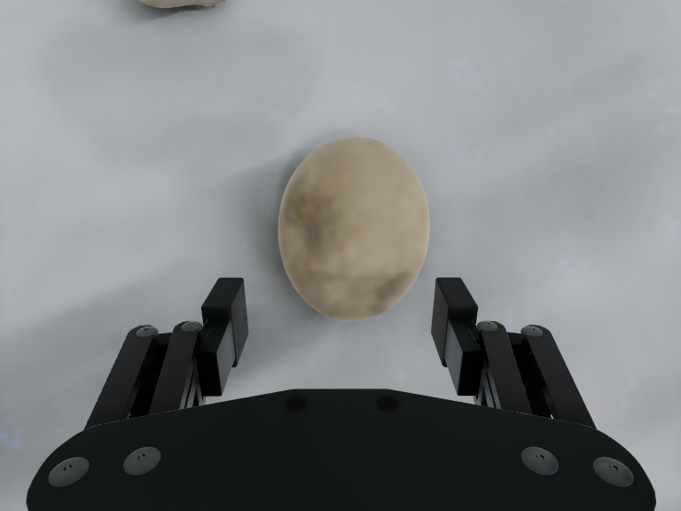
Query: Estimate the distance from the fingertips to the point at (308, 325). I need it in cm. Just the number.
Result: 5.8
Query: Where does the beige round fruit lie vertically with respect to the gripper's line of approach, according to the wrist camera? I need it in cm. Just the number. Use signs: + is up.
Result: 1.6
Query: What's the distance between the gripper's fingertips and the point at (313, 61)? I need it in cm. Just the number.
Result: 11.7
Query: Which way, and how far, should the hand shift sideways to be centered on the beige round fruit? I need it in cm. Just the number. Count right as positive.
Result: 1.2
